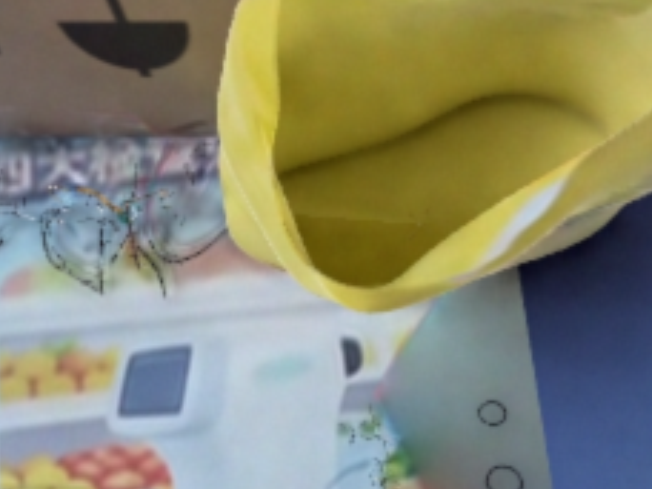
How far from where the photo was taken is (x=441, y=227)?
787 millimetres

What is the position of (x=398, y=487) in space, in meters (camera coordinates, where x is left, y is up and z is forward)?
(-0.038, -0.127, 0.726)

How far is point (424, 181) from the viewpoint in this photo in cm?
79.9

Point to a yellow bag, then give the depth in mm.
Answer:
(547, 104), 808 mm

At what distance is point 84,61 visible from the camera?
2.518ft

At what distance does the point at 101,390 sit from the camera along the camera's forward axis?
77.3 cm

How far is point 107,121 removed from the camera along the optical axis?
2.693 feet

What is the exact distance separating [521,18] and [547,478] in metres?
0.244

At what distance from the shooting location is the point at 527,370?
0.746 m

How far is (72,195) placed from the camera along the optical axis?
82.6 centimetres

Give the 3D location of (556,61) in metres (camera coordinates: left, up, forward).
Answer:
(-0.129, 0.103, 0.781)

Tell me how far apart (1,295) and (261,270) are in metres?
0.144

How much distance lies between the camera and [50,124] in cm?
82.7
